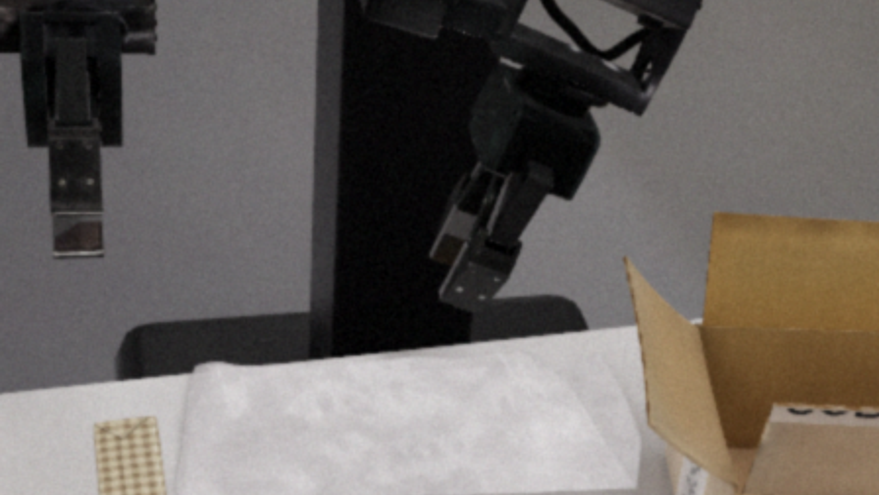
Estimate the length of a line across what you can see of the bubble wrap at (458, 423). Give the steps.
Physical span: about 27.1 cm
Opposite edges: (182, 434), (633, 417)
Span in the image = sqrt((633 - 182)^2 + (434 - 417)^2) = 451 px
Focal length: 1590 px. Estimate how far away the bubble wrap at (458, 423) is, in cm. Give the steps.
Depth = focal length * physical span / span in the image = 1590 * 27.1 / 451 = 95.5 cm
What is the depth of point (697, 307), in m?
2.427
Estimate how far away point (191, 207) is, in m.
2.460
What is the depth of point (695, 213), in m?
2.638
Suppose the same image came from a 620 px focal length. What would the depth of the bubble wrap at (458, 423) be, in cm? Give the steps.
Depth = focal length * physical span / span in the image = 620 * 27.1 / 451 = 37.3 cm
